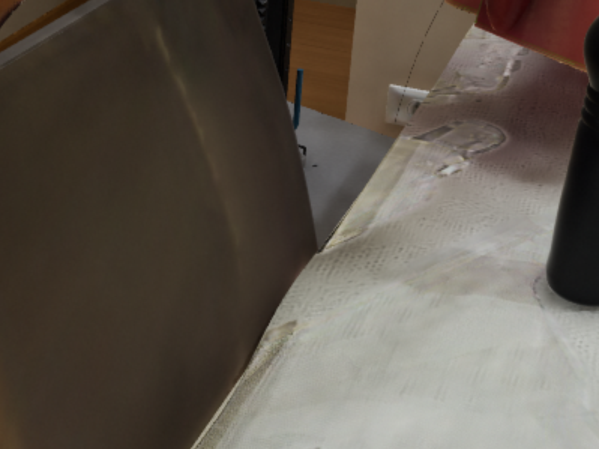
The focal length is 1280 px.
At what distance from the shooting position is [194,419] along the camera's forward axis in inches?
31.71

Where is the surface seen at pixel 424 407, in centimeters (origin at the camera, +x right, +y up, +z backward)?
(8.0, -11.7, -82.0)

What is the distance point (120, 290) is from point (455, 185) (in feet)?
1.500

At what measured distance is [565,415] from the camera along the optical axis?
2.696ft

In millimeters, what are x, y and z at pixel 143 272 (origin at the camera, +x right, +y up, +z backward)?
(-90, -28, -756)

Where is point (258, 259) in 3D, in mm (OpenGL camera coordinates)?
(-28, -24, -912)

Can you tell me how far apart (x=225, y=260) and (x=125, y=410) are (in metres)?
0.161

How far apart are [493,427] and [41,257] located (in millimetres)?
308

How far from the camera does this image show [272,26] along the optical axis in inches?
76.53

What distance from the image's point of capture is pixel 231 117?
0.893 metres

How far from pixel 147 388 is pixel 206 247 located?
117 mm

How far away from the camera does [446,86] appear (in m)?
1.329

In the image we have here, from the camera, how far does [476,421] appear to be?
0.810 meters

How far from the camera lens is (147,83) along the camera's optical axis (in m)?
0.793

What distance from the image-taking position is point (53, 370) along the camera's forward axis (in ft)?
2.191

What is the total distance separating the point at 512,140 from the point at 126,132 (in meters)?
0.548

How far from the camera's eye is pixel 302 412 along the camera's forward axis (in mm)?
808
